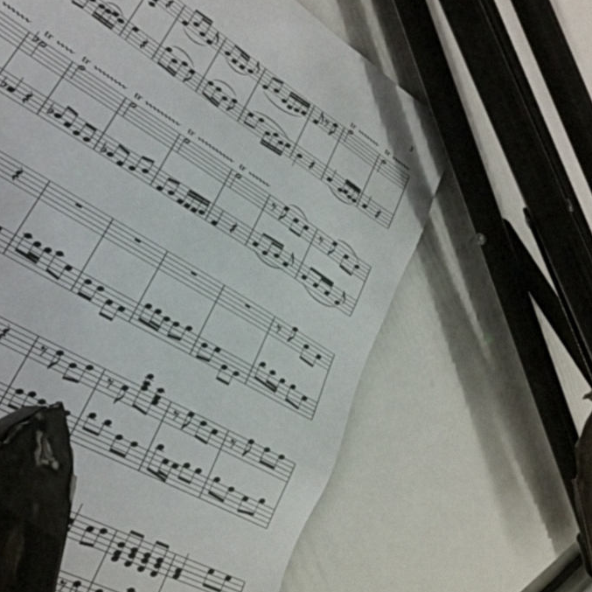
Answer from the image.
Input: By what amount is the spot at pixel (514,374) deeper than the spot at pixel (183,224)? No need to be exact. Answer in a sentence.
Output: The spot at pixel (514,374) is more remote from the camera than the spot at pixel (183,224) by 8 cm.
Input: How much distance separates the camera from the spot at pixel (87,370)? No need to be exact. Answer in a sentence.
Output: Measured from the camera, the spot at pixel (87,370) is 21 cm away.
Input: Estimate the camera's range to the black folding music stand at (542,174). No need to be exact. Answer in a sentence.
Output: In camera coordinates, the black folding music stand at (542,174) has a depth of 23 cm.
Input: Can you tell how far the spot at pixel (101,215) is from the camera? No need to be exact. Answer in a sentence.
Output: Along the camera's viewing axis, the spot at pixel (101,215) is 22 cm out.
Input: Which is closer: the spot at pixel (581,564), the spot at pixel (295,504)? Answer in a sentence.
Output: In the comparison between the spot at pixel (581,564) and the spot at pixel (295,504), the closer to the camera is the spot at pixel (295,504).
